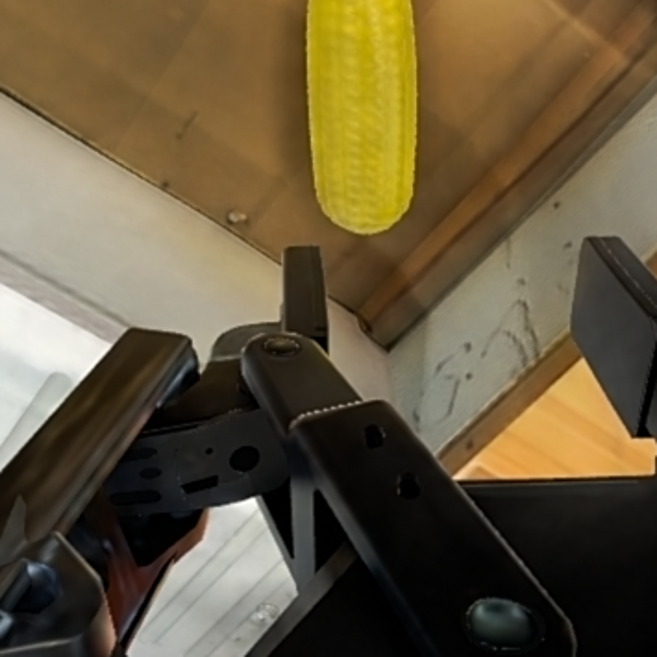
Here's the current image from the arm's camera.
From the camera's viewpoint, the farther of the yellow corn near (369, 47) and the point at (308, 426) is the yellow corn near (369, 47).
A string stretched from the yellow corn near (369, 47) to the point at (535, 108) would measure 0.070 metres.
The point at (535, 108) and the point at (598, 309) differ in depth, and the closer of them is the point at (598, 309).
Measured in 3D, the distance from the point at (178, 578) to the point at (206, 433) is 0.172 metres.
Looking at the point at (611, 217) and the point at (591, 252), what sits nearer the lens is the point at (591, 252).
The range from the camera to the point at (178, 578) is 0.272 metres.
